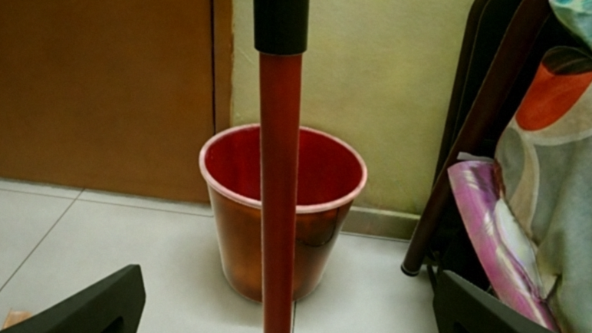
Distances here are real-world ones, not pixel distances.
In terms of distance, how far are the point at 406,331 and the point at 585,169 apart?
52.4 cm

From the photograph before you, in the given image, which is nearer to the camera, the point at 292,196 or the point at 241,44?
the point at 292,196

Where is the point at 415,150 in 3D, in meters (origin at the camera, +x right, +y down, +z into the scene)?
(0.281, -0.036, 0.877)

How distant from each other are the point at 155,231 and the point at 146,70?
1.276ft

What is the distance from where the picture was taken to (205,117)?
34.60 inches

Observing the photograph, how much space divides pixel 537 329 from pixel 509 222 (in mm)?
541

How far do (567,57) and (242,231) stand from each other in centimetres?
56.1

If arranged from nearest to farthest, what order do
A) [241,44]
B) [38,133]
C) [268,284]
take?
[268,284] → [241,44] → [38,133]

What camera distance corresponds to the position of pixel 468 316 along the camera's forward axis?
3.68 inches

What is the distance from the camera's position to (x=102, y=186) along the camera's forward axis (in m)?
1.024

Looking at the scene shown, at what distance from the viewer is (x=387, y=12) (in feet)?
2.324

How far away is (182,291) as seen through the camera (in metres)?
0.826

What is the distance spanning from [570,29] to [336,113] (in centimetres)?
44.0

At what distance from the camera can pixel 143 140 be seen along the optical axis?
0.929 meters

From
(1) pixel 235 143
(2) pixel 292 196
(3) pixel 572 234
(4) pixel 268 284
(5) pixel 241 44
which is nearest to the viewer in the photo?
(2) pixel 292 196

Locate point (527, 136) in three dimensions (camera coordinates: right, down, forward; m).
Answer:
(0.346, -0.044, 0.551)

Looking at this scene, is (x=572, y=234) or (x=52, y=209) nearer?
(x=572, y=234)

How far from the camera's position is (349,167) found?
79.5cm

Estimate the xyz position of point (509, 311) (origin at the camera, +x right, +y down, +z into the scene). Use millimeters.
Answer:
(49, 33, 84)

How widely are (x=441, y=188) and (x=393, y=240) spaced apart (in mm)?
305

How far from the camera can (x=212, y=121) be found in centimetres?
88.3

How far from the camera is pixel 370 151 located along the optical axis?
887 mm

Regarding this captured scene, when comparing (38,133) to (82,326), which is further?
(38,133)
